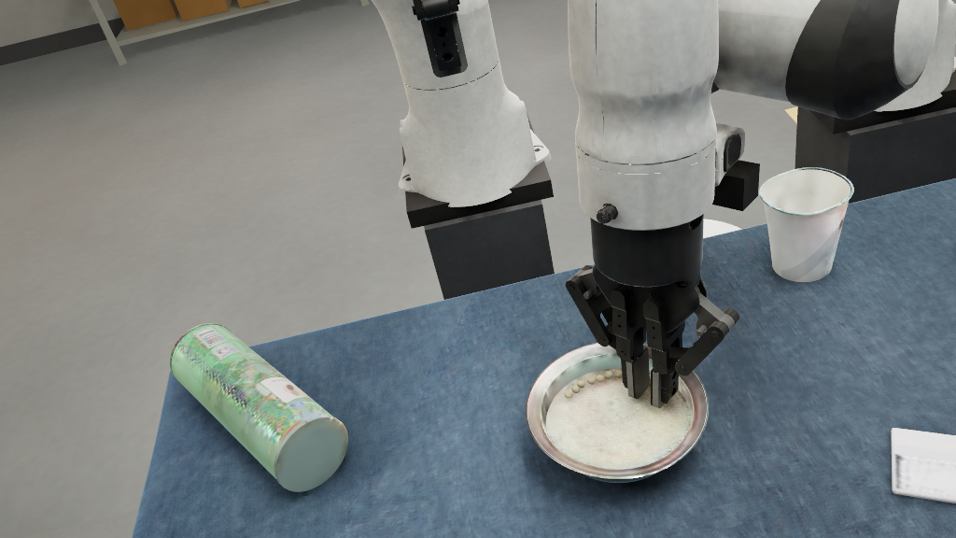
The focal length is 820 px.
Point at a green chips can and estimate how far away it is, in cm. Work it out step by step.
Pixel: (246, 415)
Edges: (217, 419), (268, 363)
Span in the image = √((268 - 217)² + (419 - 363)²) = 76 px
Actual span ≈ 6.3 cm
Depth = focal length · actual span / span in the image = 820 · 6.3 / 76 = 68.0 cm
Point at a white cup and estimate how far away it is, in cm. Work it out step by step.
Pixel: (808, 253)
Edges: (781, 276), (813, 167)
Span in the image = √((813 - 781)² + (276 - 167)²) = 114 px
Actual span ≈ 10.4 cm
Depth = focal length · actual span / span in the image = 820 · 10.4 / 114 = 74.8 cm
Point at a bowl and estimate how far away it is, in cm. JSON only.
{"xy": [695, 391], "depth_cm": 62.2}
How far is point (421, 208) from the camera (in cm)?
94.0
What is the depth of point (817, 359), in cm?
67.5
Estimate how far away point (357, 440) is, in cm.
70.3
